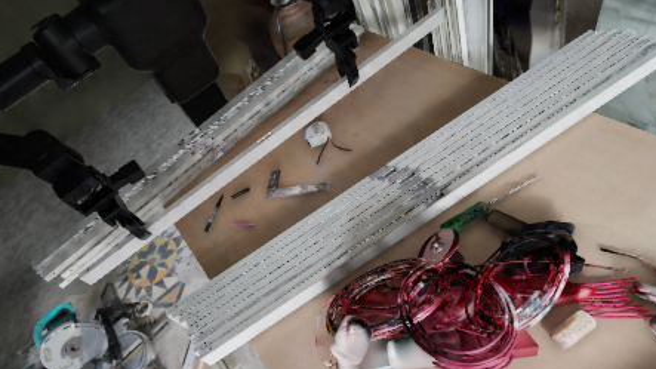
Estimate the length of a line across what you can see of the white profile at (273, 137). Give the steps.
Real size ≈ 129.8 cm
Edge pixels: (83, 280), (444, 10)
Apparent size = sqrt((444 - 83)^2 + (280 - 10)^2) = 451 px
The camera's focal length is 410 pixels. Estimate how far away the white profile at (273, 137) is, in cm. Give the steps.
Distance from the camera = focal length * real size / apparent size = 410 * 129.8 / 451 = 118.0 cm
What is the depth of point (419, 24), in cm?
121.5
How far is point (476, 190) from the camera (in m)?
0.967
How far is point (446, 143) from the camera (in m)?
1.018
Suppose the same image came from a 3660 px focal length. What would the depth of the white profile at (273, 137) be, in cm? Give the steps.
Distance from the camera = focal length * real size / apparent size = 3660 * 129.8 / 451 = 1053.4 cm
